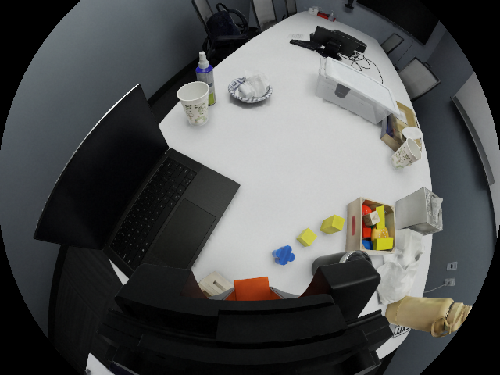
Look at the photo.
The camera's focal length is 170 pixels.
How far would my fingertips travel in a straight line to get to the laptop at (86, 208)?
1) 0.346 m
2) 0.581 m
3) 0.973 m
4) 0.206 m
1)
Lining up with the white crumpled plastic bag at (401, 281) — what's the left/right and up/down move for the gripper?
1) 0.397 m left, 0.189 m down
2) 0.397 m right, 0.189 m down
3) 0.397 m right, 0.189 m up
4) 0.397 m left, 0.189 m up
2)
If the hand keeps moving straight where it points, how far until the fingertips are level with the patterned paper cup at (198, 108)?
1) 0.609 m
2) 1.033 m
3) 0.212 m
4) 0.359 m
4)
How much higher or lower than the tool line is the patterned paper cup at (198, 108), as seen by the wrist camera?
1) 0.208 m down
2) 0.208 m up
2)
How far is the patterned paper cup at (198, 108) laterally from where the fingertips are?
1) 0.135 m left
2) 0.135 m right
1)
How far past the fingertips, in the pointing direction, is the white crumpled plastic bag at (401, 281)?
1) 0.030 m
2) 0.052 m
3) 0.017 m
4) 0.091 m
4)
